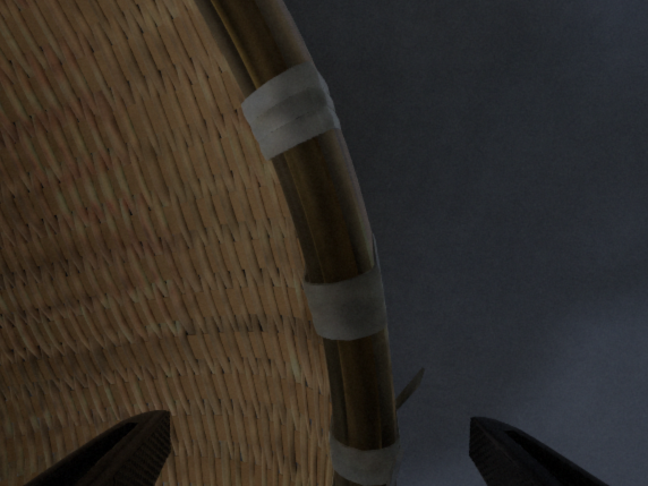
Q1. distance the spot at pixel (622, 359) and the spot at pixel (622, 18)
Give it in inches. Round it. Spell it out.
A1. Four inches.

Q2. What distance separates the spot at pixel (621, 101) from the camera (inches)? Round it. Spell it out.
A2. Four inches.

Q3. distance camera the spot at pixel (412, 421)
Give it in inches. Round it. Spell it out.
A3. Six inches.

Q4. What's the depth of the spot at pixel (622, 359) in this frame (inches)? Round it. Spell it out.
A4. Six inches.

Q5. Find the real distance, not the image one, between the spot at pixel (14, 467) and the spot at pixel (69, 104). Give it in inches. Round it. Spell it out.
A5. Seven inches.

Q6. Please tell me the depth of the spot at pixel (556, 441) as seen from the camera. Give it in inches. Round it. Spell it out.
A6. Six inches.

Q7. Depth-wise, how much farther is the spot at pixel (69, 104) than the spot at pixel (622, 18) (inches)? Round it. Spell it out.
A7. One inch.

Q8. From the camera, how far is the spot at pixel (14, 467) (inches)? Round it. Spell it out.
A8. Seven inches.

